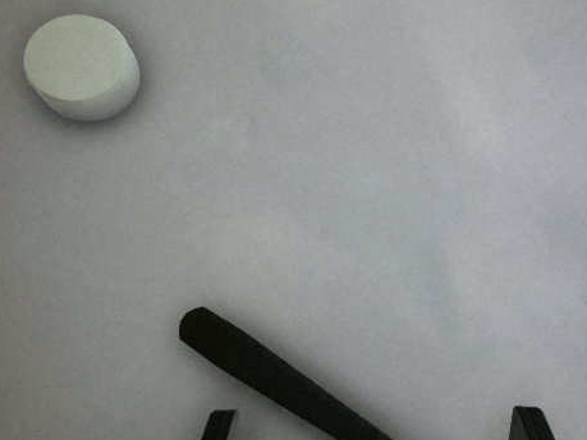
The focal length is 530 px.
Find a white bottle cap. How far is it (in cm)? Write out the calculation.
Position in the image: (60, 73)
Edge pixels: (47, 102), (118, 30)
Size in pixels = sqrt((118 - 47)^2 + (102 - 30)^2) = 101 px
Physical size: about 2.9 cm
Distance from the camera = focal length * physical size / size in pixels = 530 * 2.9 / 101 = 15.2 cm
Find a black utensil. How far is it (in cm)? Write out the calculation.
Position in the image: (244, 351)
Edge pixels: (278, 405), (300, 372)
Size in pixels = sqrt((300 - 278)^2 + (405 - 372)^2) = 40 px
Physical size: about 1.0 cm
Distance from the camera = focal length * physical size / size in pixels = 530 * 1.0 / 40 = 13.2 cm
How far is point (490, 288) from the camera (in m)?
0.167
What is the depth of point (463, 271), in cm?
16.7
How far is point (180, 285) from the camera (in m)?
0.154
